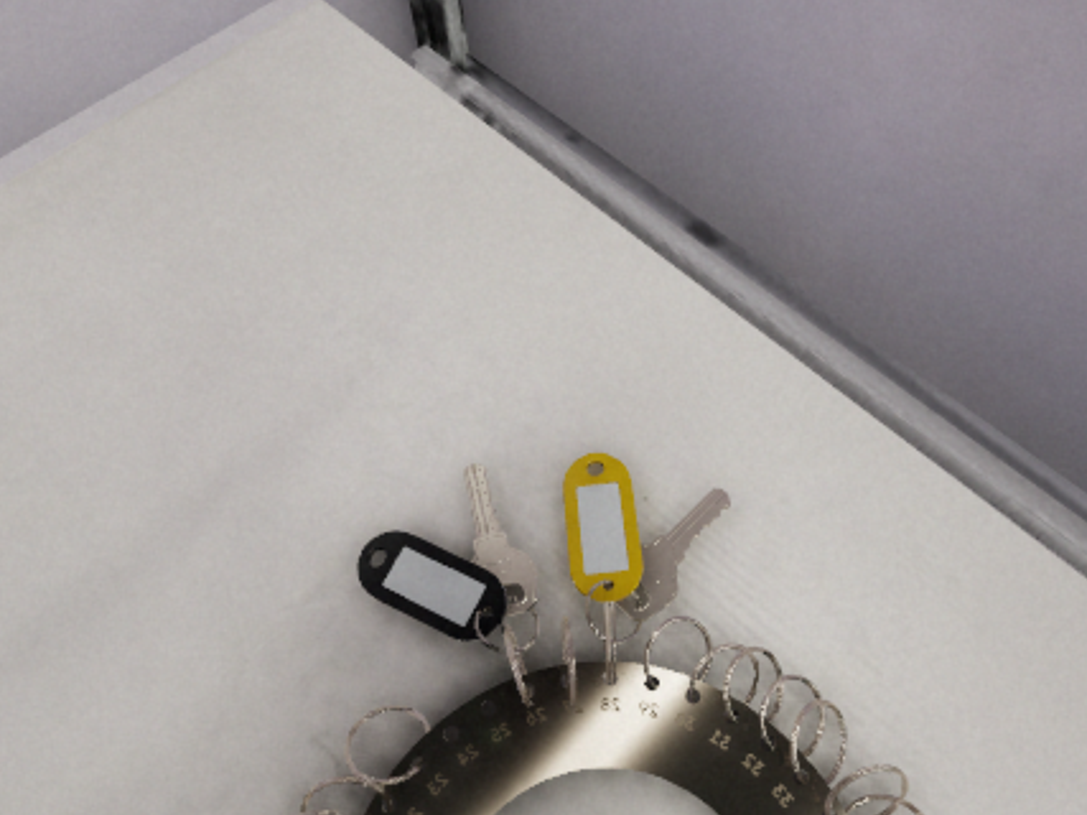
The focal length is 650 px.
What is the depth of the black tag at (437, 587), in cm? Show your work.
True size ≈ 4.9 cm
Edge pixels: (363, 550), (503, 620)
Apparent size = √((503 - 363)² + (620 - 550)²) = 157 px
Distance = focal length · true size / apparent size = 650 · 4.9 / 157 = 20.3 cm
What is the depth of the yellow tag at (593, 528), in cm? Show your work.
True size ≈ 2.1 cm
Edge pixels: (568, 532), (636, 523)
Apparent size = √((636 - 568)² + (532 - 523)²) = 69 px
Distance = focal length · true size / apparent size = 650 · 2.1 / 69 = 19.8 cm
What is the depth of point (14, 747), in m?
0.18
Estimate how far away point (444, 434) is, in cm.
21.7
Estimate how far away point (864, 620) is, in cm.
19.4
